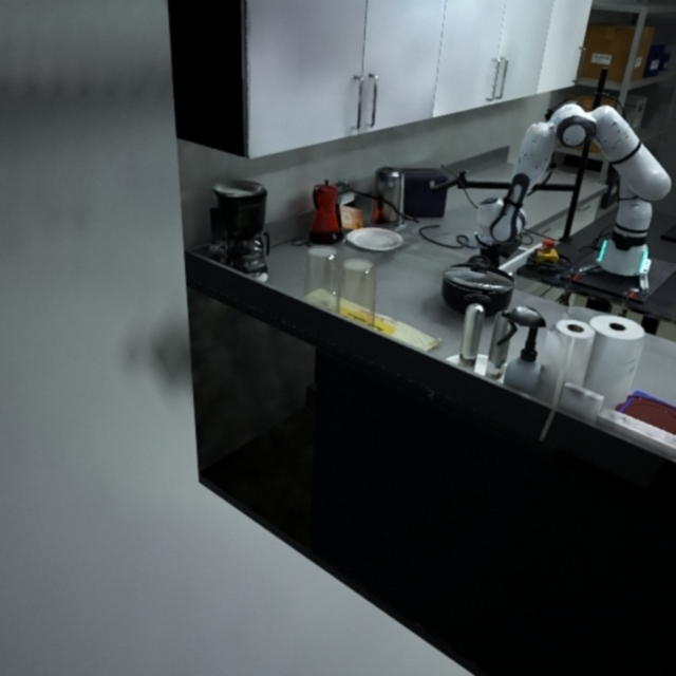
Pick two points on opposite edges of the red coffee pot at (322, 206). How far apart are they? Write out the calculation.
True size ≈ 19.9 cm
Opposite edges: (324, 184), (324, 234)
Apparent size = 234 - 184 = 50 px
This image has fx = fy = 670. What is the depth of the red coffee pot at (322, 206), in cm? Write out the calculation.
Depth = focal length * true size / apparent size = 670 * 19.9 / 50 = 266.7 cm
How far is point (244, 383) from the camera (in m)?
2.898
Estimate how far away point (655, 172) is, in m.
2.198
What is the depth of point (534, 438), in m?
1.693
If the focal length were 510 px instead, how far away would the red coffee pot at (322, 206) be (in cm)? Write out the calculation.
Depth = focal length * true size / apparent size = 510 * 19.9 / 50 = 203.0 cm
